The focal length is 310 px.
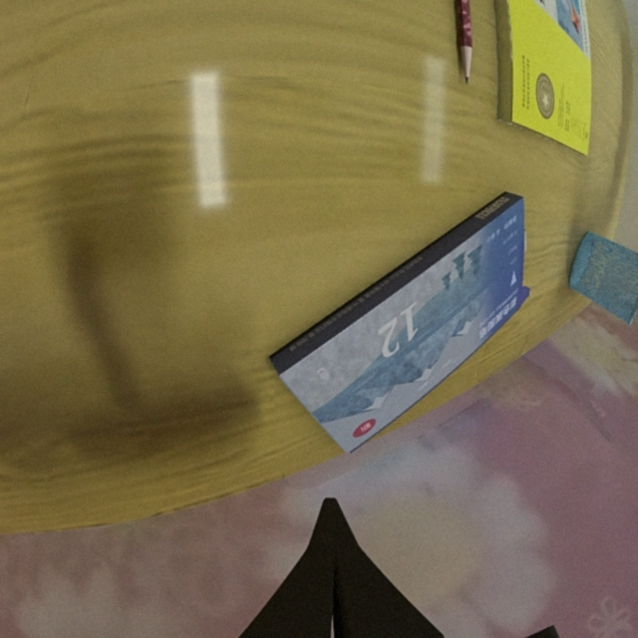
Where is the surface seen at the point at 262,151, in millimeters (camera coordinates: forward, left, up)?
(103, 21, 62)

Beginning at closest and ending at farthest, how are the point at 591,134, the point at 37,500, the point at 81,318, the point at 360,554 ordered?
the point at 360,554 < the point at 81,318 < the point at 37,500 < the point at 591,134

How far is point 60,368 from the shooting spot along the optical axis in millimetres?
101

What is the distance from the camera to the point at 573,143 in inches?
6.84

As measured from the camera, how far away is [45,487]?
0.12 m

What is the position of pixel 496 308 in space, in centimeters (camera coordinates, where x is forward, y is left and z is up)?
(20.3, -13.1, 0.8)

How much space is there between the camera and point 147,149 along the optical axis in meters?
0.08

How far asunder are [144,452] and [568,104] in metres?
0.39

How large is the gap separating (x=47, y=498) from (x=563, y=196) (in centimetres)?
48.2

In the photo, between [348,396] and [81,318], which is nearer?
[81,318]

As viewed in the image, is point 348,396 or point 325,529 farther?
point 348,396

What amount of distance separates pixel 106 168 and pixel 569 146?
12.29 inches

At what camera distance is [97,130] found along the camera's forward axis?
72 millimetres

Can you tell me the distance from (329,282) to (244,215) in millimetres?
52

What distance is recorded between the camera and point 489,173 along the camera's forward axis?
0.523 ft

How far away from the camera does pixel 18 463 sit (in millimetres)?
104

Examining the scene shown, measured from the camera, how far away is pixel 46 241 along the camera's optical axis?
7.9 cm
